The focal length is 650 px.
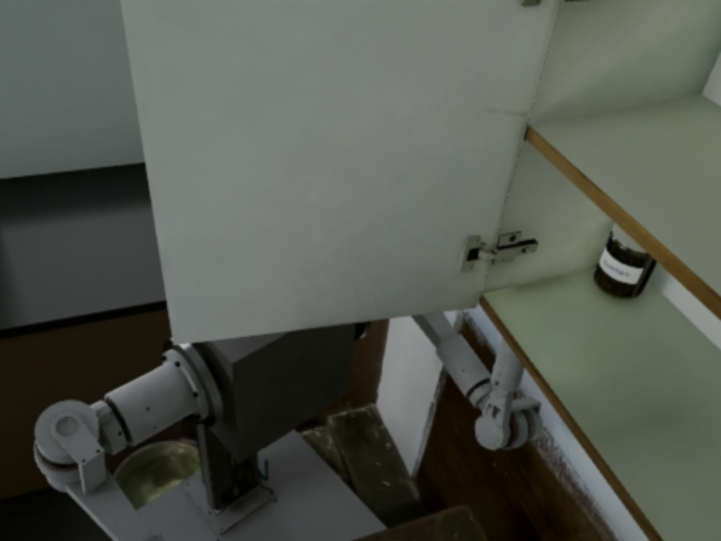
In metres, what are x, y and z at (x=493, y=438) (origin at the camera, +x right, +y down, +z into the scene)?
(0.242, 0.307, 1.182)

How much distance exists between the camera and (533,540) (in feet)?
5.111

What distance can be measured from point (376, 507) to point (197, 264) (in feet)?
5.421

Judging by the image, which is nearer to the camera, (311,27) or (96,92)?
(311,27)

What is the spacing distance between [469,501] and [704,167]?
1378 mm

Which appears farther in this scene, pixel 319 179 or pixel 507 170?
pixel 507 170

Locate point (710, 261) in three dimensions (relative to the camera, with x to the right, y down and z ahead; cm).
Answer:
(32.9, -0.8, 61.1)

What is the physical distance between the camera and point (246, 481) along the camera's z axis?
1799 mm

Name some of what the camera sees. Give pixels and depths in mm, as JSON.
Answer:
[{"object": "rosemary jar", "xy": [611, 269], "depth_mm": 970}]

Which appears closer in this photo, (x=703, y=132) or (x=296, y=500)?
(x=703, y=132)

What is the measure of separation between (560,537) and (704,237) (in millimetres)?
1023

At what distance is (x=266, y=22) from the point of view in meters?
0.638

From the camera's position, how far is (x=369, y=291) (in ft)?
3.010

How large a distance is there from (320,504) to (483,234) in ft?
3.926

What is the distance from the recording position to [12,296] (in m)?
1.782

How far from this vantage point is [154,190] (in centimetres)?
72.8

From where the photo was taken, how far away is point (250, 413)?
3.693 ft

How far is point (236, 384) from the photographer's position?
1.053 m
